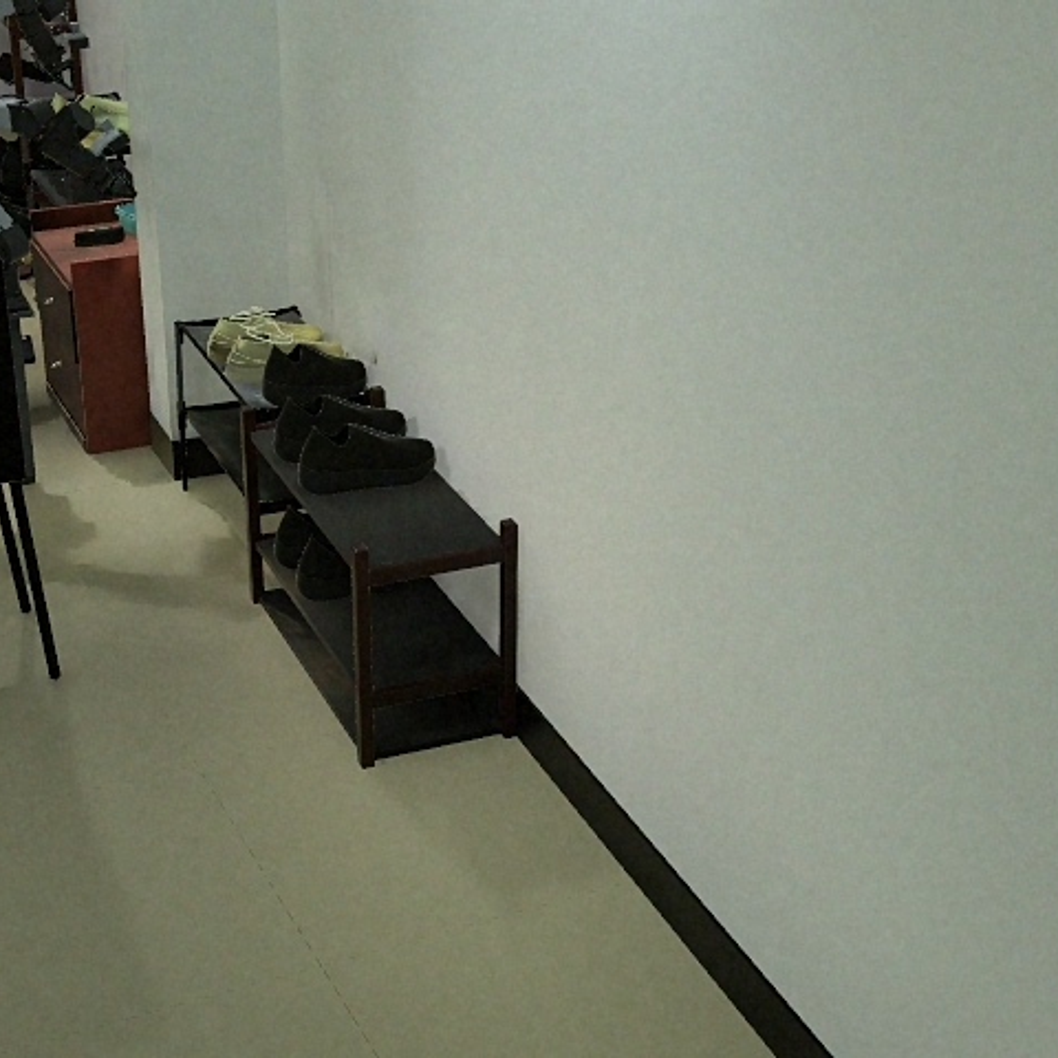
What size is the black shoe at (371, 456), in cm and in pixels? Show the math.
Real span ≈ 24.8 cm
Edge pixels: (300, 462), (435, 452)
Apparent span = sqrt((435 - 300)^2 + (462 - 452)^2) = 135 px
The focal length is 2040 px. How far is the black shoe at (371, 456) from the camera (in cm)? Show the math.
Distance from the camera = focal length * real span / apparent span = 2040 * 24.8 / 135 = 374.8 cm
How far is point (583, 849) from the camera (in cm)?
321.6
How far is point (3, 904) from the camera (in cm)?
310.8
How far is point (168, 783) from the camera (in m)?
3.410
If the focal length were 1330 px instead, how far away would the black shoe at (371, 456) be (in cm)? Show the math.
Distance from the camera = focal length * real span / apparent span = 1330 * 24.8 / 135 = 244.3 cm
